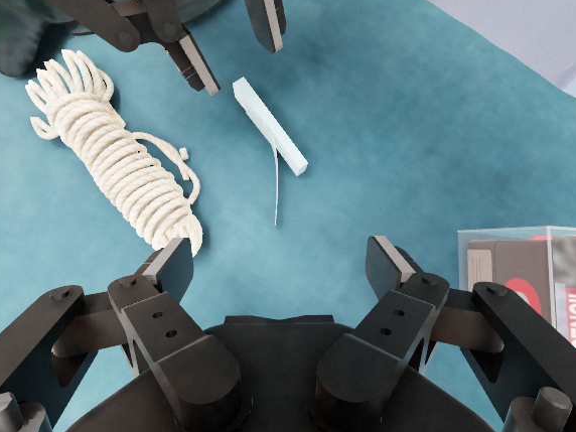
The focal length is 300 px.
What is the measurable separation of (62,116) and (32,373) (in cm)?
17.9

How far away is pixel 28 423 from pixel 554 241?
195mm

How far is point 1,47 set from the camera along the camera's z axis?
0.686 ft

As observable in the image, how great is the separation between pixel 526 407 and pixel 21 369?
0.113m

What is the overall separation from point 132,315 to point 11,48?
0.841ft

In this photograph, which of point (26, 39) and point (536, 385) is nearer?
point (536, 385)

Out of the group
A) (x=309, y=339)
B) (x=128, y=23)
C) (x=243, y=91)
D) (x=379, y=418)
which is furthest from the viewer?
(x=243, y=91)

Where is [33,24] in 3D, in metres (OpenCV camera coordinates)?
(-0.184, -0.138, 0.210)

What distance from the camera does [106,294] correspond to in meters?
0.100

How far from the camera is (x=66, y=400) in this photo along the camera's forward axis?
0.270 ft

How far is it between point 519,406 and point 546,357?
13mm

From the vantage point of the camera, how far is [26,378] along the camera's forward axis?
68 mm

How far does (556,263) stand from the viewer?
13.7 cm

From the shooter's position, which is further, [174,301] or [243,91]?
[243,91]

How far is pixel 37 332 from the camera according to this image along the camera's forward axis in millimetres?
76

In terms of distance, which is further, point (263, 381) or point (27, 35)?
point (27, 35)

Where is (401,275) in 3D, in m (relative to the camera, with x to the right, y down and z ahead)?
(0.041, 0.021, 0.108)

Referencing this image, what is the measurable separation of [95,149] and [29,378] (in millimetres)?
153

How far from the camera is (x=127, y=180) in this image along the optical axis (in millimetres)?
182

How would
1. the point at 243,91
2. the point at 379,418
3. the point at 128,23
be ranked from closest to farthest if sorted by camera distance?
the point at 379,418 → the point at 128,23 → the point at 243,91

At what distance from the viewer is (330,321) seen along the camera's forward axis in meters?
0.084

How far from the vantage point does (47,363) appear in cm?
7.5

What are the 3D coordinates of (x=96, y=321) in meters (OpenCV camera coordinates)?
(-0.060, 0.033, 0.092)
